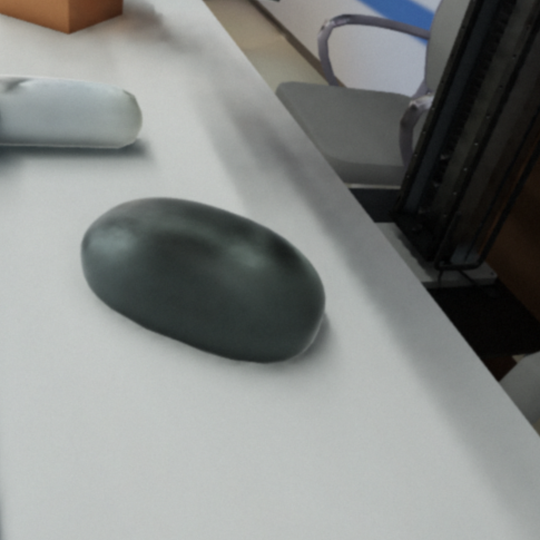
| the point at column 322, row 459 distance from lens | 184 mm |
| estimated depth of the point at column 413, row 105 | 1079 mm |
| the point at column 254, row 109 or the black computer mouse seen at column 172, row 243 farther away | The point at column 254, row 109 |
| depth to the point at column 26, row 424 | 174 mm |
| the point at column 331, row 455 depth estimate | 185 mm |
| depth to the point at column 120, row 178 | 300 mm |
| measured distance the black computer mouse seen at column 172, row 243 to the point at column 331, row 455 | 94 mm |
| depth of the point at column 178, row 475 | 170 mm |
